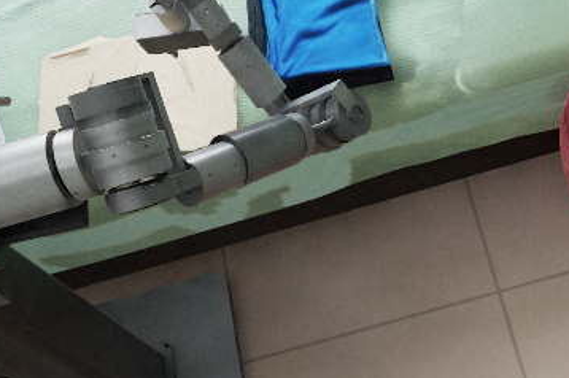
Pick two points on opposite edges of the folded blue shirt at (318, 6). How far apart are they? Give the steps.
True size ~ 23.2 cm
Endpoints: (257, 13), (376, 1)
Size in pixels = sqrt((376 - 257)**2 + (13 - 1)**2) = 120 px
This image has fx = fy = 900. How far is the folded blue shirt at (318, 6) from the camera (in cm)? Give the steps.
Distance from the camera = focal length * true size / size in pixels = 900 * 23.2 / 120 = 174.0 cm
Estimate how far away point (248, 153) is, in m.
1.28
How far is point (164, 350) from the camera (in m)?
2.01
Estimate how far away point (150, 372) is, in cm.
189.6
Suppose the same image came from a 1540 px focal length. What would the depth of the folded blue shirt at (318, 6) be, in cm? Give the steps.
Distance from the camera = focal length * true size / size in pixels = 1540 * 23.2 / 120 = 297.7 cm
